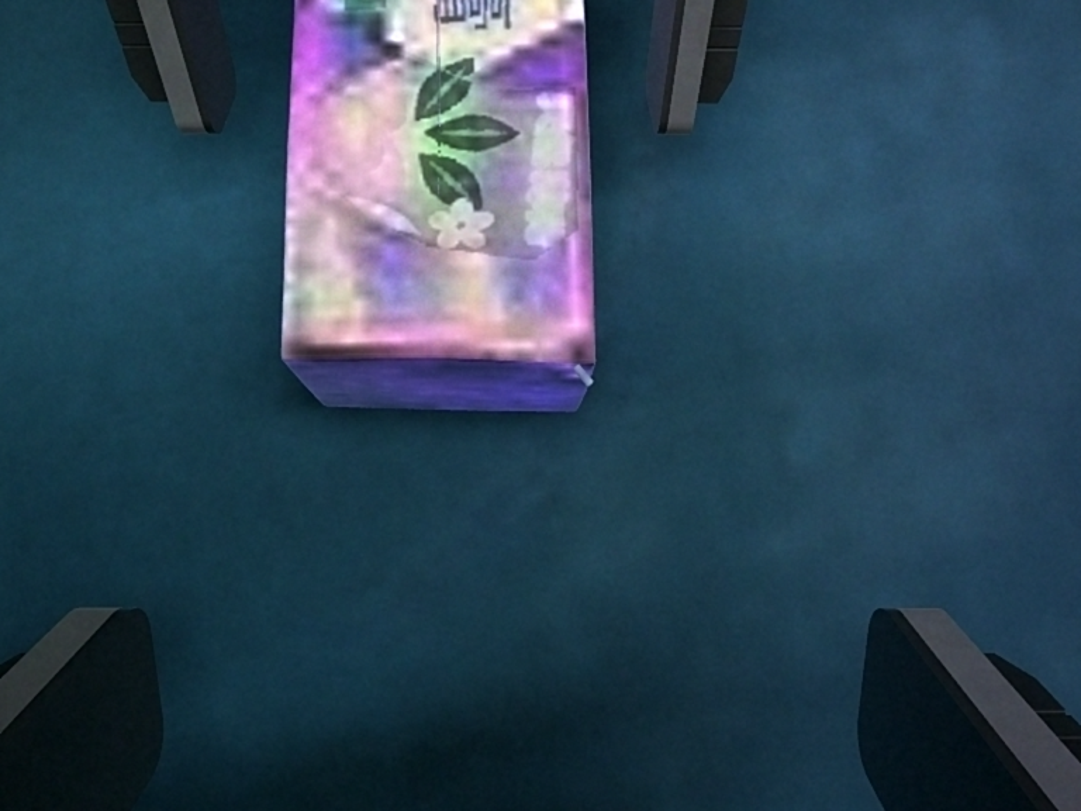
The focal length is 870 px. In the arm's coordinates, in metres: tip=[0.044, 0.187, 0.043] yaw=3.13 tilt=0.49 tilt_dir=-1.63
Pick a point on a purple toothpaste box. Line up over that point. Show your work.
Purple toothpaste box: at (434, 134)
Spot straight below the gripper: (513, 628)
Offset right in the picture ~ -0.015 m
Offset up in the picture ~ 0.088 m
Picture right, in the arm's axes = (cos(yaw), sin(yaw)) = (cos(3.13), sin(3.13)) = (-1.000, 0.012)
Picture up, in the arm's axes = (-sin(yaw), cos(yaw)) = (-0.012, -1.000)
Move = offset right * picture right + offset up * picture up = -0.015 * (-1.000, 0.012) + 0.088 * (-0.012, -1.000) = (0.014, -0.088) m
New position = tip + move = (0.044, 0.187) + (0.014, -0.088) = (0.058, 0.099) m
Distance to move = sqrt(0.014**2 + (-0.088)**2) = 0.089 m
Lined up before the move (within 0.02 m)? 0.089 >= 0.02, so no
